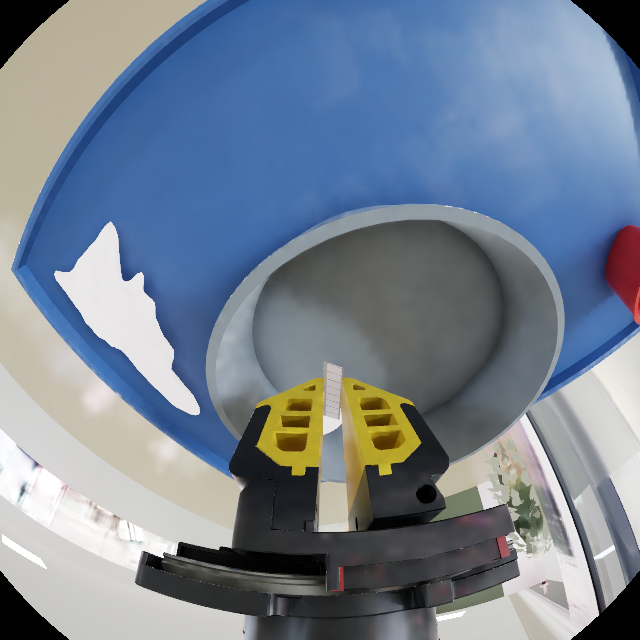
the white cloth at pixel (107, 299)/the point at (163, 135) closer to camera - The point at (163, 135).
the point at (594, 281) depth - 5 in.
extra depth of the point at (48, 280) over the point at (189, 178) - 1 in.
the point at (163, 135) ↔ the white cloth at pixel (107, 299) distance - 4 in.
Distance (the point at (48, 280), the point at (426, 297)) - 10 in.
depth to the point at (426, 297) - 6 in.
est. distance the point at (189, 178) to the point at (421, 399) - 8 in.
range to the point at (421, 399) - 7 in.
